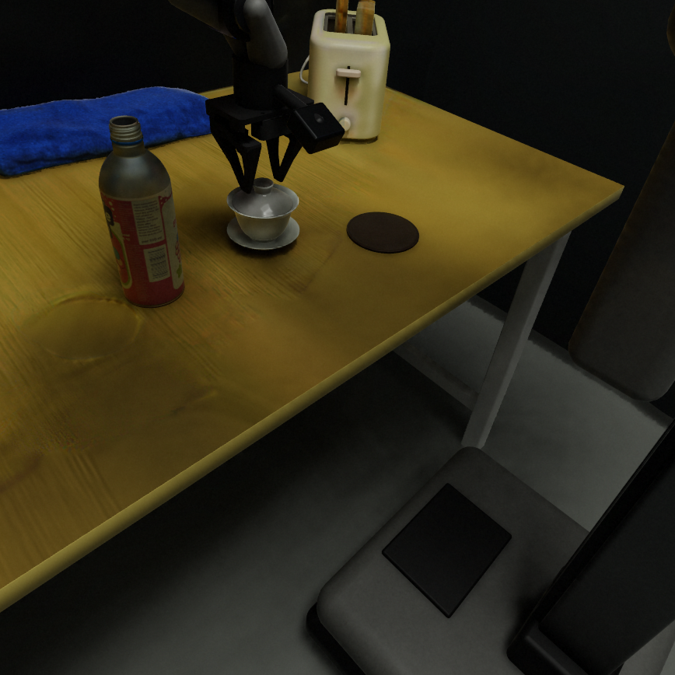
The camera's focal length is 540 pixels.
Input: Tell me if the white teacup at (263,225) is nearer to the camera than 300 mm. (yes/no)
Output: no
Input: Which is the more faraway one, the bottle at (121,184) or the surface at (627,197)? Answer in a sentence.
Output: It's the surface at (627,197).
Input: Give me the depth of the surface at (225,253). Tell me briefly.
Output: Roughly 672 mm.
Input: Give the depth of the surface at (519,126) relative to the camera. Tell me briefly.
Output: 1381 mm.
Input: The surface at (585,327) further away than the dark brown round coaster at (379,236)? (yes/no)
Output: no
